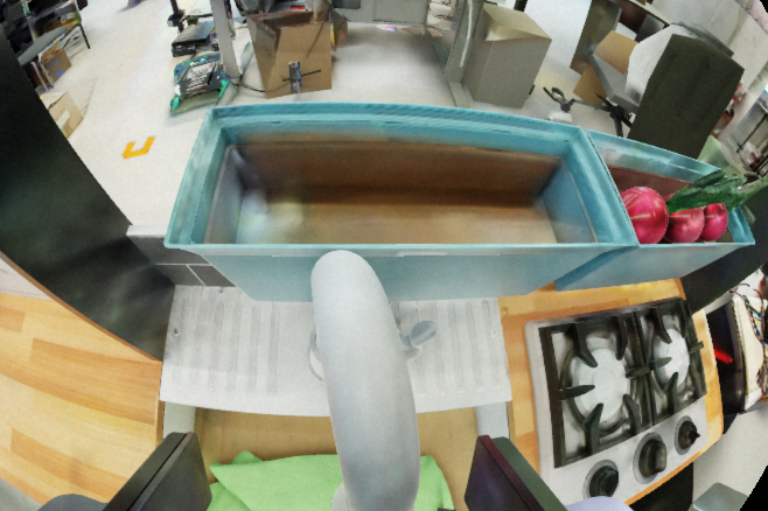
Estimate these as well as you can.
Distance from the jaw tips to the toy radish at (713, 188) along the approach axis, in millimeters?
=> Approx. 63 mm
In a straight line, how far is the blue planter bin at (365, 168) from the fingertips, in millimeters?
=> Approx. 184 mm
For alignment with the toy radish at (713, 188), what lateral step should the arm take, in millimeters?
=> Right 274 mm
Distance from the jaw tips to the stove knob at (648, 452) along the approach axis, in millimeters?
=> Approx. 121 mm
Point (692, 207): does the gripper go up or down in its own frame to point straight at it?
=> Up
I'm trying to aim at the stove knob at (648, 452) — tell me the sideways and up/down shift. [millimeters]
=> Right 314 mm, then down 162 mm
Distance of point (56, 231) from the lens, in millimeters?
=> Approx. 140 mm
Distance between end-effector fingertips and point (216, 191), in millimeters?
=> Approx. 161 mm
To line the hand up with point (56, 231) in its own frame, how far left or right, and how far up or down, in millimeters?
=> Left 166 mm, then up 61 mm
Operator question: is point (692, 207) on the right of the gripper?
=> Yes
